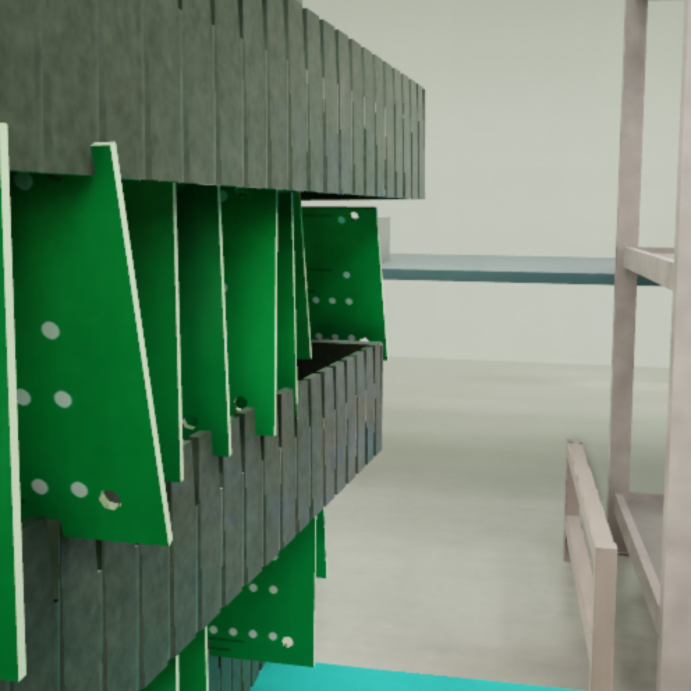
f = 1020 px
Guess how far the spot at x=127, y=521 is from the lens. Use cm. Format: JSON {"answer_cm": 14.0}
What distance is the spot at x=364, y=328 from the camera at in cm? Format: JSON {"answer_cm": 35.6}
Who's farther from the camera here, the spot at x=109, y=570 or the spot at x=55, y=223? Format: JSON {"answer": "spot at x=109, y=570"}
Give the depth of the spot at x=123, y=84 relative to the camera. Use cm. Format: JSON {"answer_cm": 12.5}
